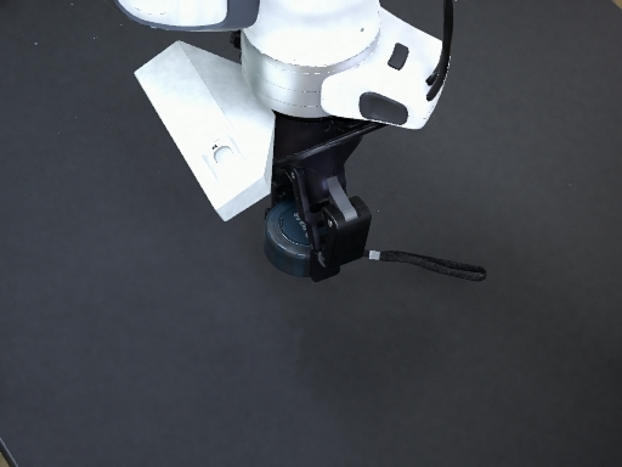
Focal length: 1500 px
Estimate how far from the lens the spot at pixel <266, 135> is.
(A) 93.4 centimeters
(B) 184.3 centimeters
(C) 131.2 centimeters
(A)
Tell me the distance from the viewpoint to the spot at pixel <213, 367>.
(A) 55.4 centimeters
(B) 112.0 centimeters
(B)
From this vantage point, how far off is the spot at pixel <570, 1>?
(A) 139.8 centimeters
(B) 269.9 centimeters
(A)
Please report the distance between the lens and the spot at pixel <422, 337>.
(A) 114.5 centimeters
(B) 188.5 centimeters
(A)
What's the distance to the spot at pixel <214, 454> from the camera position?
(A) 107.2 centimeters
(B) 72.4 centimeters
(C) 48.9 centimeters
(A)
How far does the spot at pixel <552, 219> lie from the point of view of this shot?
(A) 122.6 centimeters
(B) 66.2 centimeters
(A)
How long would a straight line from the spot at pixel <570, 1> to the spot at pixel <552, 219> be?
(A) 27.0 centimeters
(B) 15.3 centimeters
(A)
Depth to the spot at pixel <431, 409>, please.
(A) 110.4 centimeters
(B) 54.0 centimeters
(C) 225.9 centimeters
(D) 26.4 centimeters
(A)
